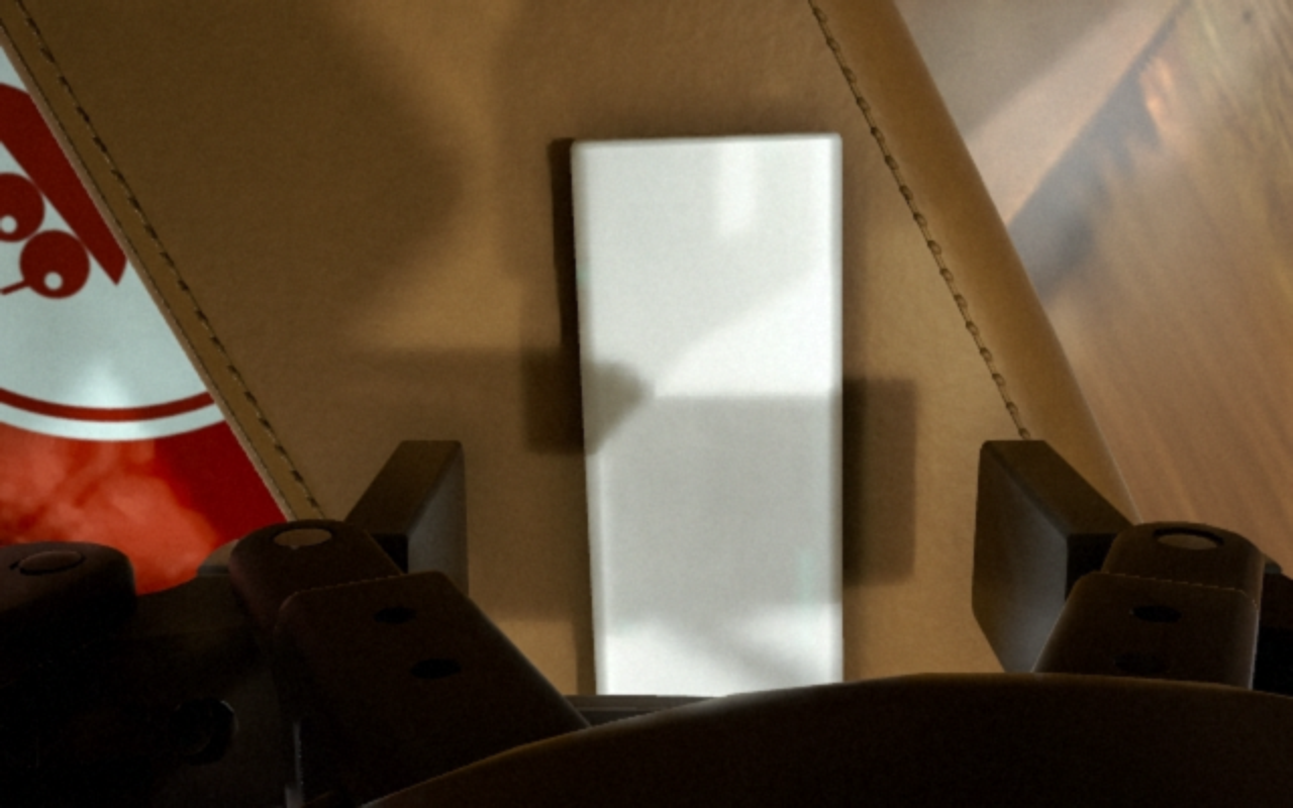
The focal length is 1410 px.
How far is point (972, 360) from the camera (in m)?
0.182
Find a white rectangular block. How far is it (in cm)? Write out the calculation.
Location: (720, 235)
Endpoints: (584, 419), (842, 410)
Span in pixels = √((842 - 584)² + (419 - 410)²) = 258 px
Physical span ≈ 3.2 cm
Depth = focal length · physical span / span in pixels = 1410 · 3.2 / 258 = 17.5 cm
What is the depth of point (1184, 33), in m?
0.837
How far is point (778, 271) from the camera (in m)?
0.170
